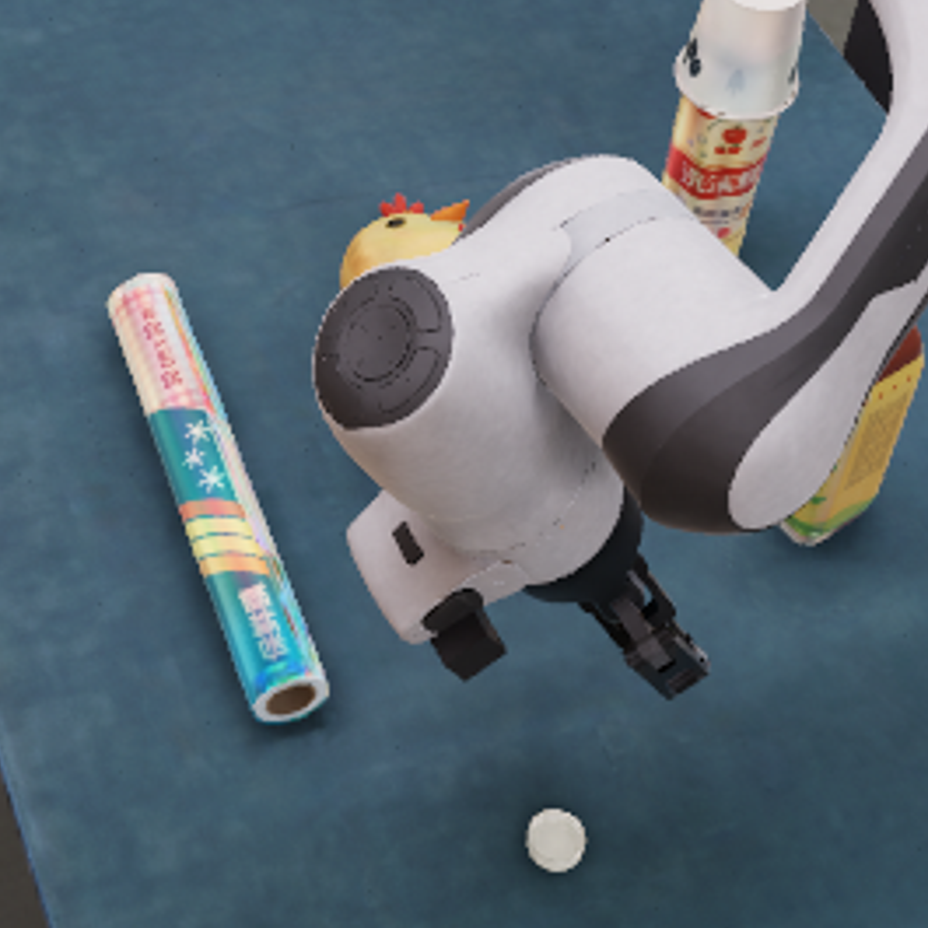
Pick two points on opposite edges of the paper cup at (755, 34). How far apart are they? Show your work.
Real size: about 6.1 cm
Edge pixels: (693, 28), (801, 39)
Size in pixels = sqrt((801 - 693)^2 + (39 - 28)^2) = 109 px
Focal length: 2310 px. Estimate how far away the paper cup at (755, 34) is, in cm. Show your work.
Depth = focal length * real size / size in pixels = 2310 * 6.1 / 109 = 129.3 cm
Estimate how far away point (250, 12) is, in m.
1.65
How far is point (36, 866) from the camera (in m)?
1.21
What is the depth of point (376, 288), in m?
0.96
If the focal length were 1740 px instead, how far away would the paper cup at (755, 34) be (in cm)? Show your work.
Depth = focal length * real size / size in pixels = 1740 * 6.1 / 109 = 97.4 cm
